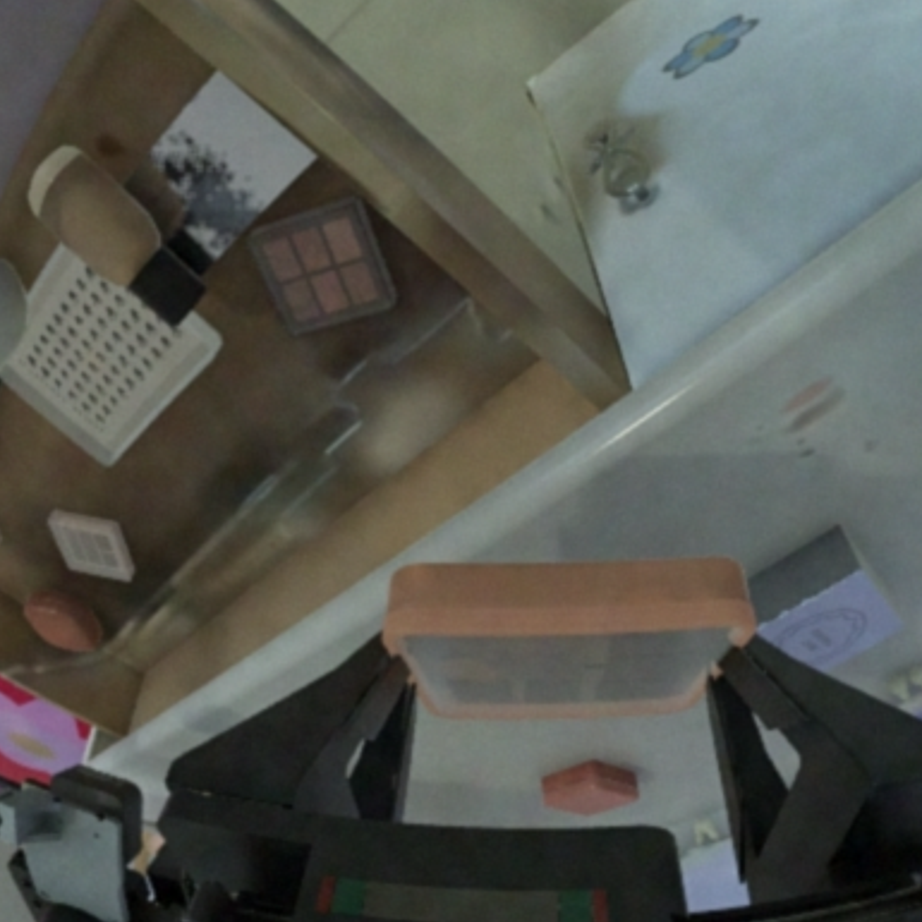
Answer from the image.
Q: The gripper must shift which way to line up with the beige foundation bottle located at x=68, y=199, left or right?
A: Left for the beige foundation bottle located at x=68, y=199.
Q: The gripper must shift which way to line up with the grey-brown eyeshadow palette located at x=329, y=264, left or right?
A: Left for the grey-brown eyeshadow palette located at x=329, y=264.
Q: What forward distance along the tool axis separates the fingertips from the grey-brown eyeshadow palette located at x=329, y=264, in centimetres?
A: It's 17.0 centimetres.
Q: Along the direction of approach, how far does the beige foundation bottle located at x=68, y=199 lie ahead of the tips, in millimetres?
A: That'd be 113 millimetres.
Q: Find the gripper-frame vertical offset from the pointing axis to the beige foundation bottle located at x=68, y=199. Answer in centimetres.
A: Move the gripper 11.4 centimetres up.
